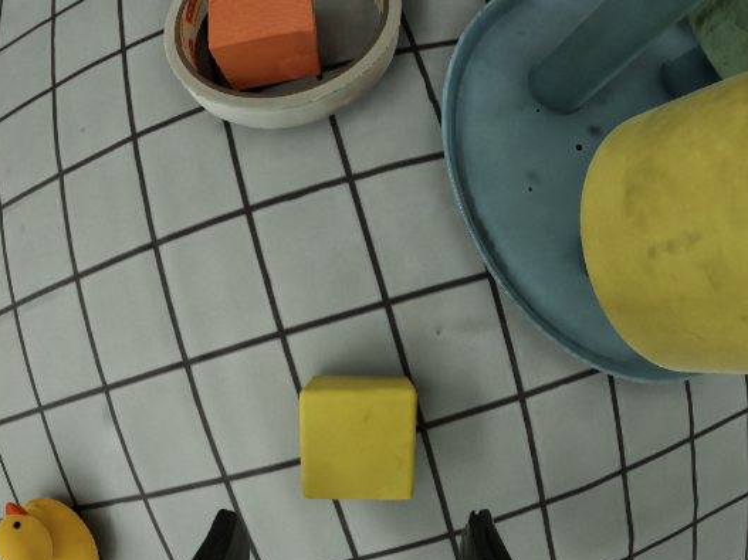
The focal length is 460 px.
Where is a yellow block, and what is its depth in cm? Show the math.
Pixel: (376, 428)
Edge pixels: (299, 437), (415, 437)
Apparent size = 415 − 299 = 116 px
Actual size ≈ 3.3 cm
Depth = focal length × actual size / apparent size = 460 × 3.3 / 116 = 13.1 cm
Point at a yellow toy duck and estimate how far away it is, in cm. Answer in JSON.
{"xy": [66, 542], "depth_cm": 14.7}
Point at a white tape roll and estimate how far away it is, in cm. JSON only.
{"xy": [324, 92], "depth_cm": 13.7}
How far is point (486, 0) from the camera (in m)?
0.152
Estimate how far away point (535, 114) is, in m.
0.153
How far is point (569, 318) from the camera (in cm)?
15.9
